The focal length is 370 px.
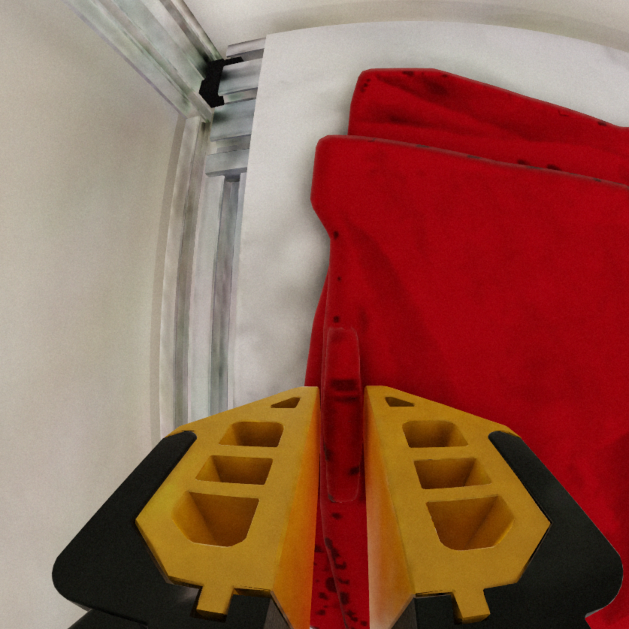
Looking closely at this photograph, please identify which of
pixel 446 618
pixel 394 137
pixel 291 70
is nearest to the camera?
pixel 446 618

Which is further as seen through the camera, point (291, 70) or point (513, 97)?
point (291, 70)

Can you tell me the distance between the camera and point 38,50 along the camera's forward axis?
3.69 inches

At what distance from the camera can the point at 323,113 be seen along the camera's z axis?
138 millimetres

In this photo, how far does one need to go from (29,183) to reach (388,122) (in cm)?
13.8

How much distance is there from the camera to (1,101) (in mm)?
85

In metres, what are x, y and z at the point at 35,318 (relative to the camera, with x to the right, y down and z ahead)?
(-0.108, 0.001, 0.116)

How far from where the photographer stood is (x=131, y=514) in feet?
0.126

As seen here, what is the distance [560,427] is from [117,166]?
21.7cm

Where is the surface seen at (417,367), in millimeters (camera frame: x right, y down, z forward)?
(30, 16, 106)

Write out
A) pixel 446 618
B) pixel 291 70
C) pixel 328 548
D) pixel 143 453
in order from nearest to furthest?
pixel 446 618 < pixel 328 548 < pixel 291 70 < pixel 143 453

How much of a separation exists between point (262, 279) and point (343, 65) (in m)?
0.101

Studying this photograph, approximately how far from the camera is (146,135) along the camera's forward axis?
176 mm

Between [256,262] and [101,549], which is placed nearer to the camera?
[101,549]

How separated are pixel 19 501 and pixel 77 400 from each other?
52mm

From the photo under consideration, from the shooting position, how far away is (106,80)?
0.448ft

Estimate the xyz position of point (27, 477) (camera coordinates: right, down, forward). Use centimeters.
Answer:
(-11.1, 6.1, 10.3)

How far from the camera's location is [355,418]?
8.3 centimetres

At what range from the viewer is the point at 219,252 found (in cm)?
17.1

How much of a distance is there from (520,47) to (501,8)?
0.032 metres

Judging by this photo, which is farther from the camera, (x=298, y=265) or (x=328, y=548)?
(x=298, y=265)

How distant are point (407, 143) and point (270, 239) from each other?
0.062 metres

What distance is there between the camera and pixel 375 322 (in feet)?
0.342
